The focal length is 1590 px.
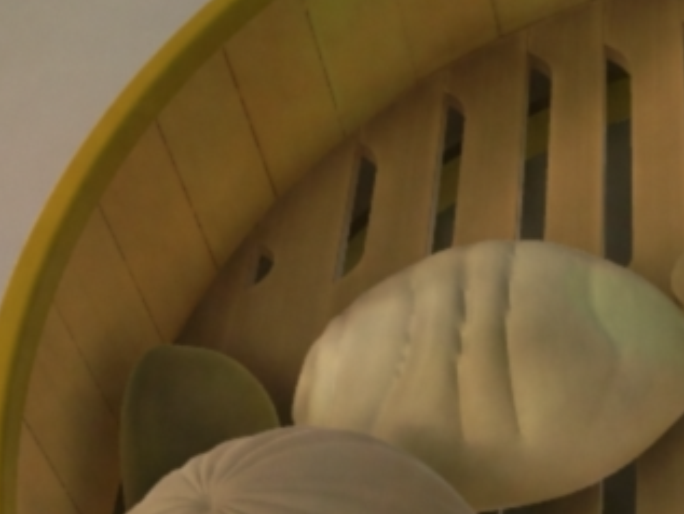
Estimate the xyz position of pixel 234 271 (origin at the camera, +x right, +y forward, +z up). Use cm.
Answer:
(-1.7, 25.3, -0.2)

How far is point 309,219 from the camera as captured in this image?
10.13 inches

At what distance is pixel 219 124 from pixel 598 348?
2.90 inches

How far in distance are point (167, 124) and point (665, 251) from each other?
0.076m

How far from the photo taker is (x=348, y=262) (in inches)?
10.86

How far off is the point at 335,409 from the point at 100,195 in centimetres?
4.4

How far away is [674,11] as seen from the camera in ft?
0.893

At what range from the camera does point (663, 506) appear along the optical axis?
0.677ft

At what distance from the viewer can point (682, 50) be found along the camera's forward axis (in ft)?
0.869

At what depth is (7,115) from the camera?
0.338m

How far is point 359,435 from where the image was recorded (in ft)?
0.604

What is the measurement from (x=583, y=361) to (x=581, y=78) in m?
0.079

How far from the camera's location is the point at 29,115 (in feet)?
1.104

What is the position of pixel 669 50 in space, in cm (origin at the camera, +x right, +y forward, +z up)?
(5.5, 26.6, 3.5)

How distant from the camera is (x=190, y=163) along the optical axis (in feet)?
0.790

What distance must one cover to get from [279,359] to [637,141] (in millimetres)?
67

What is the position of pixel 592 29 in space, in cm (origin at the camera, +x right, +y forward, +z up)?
(4.4, 27.4, 4.0)

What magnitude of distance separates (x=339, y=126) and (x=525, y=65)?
0.034 m
